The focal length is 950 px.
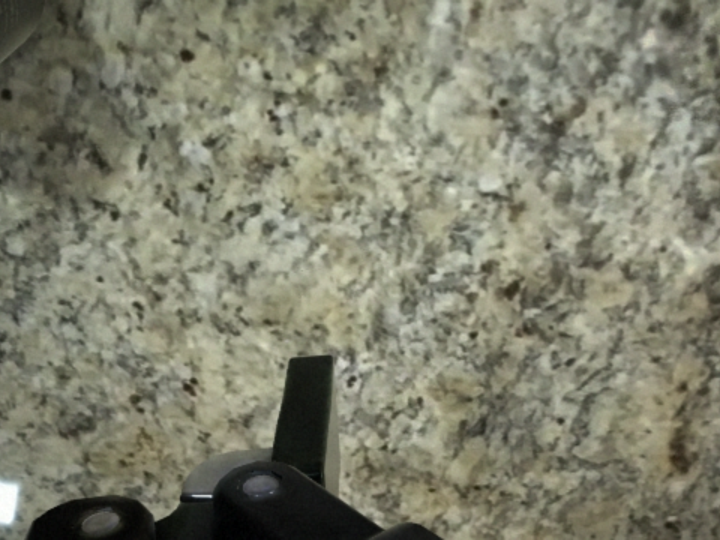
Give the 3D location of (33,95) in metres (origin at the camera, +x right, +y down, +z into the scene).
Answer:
(-0.131, -0.070, 0.379)

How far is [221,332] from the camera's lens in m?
0.434

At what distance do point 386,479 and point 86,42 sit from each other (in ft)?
0.825

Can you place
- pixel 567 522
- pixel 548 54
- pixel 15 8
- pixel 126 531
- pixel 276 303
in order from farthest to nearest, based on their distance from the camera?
pixel 567 522, pixel 276 303, pixel 548 54, pixel 15 8, pixel 126 531

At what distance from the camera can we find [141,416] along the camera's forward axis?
17.98 inches

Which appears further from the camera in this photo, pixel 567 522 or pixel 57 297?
pixel 567 522

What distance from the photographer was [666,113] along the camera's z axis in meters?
0.383

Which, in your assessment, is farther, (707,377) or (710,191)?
(707,377)

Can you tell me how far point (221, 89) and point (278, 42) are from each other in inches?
1.18

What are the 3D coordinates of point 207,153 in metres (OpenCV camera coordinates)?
(-0.063, -0.048, 0.391)

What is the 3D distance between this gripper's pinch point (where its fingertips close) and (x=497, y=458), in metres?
0.309

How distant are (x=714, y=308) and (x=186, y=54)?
25.6 centimetres

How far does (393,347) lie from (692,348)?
0.452 ft

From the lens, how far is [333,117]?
0.384 metres

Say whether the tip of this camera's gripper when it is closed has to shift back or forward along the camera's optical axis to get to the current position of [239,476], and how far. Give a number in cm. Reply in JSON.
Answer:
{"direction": "back", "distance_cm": 5.6}

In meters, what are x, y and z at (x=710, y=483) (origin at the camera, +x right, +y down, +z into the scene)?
(0.176, 0.108, 0.478)

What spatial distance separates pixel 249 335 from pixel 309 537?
0.334m

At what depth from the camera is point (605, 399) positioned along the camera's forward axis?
1.484 ft

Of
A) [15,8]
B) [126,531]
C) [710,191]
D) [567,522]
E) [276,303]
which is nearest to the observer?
[126,531]

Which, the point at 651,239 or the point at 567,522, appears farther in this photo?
the point at 567,522

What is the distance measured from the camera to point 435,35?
1.206 ft

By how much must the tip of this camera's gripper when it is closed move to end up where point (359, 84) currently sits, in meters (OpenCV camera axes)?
(-0.039, -0.091, 0.206)

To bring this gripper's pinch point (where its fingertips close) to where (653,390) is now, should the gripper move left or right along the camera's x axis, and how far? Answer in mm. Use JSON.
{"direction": "right", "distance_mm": 101}

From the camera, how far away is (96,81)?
0.376 m

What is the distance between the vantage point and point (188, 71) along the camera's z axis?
37.4cm

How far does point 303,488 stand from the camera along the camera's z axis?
0.371 ft

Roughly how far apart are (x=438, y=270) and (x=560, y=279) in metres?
0.054
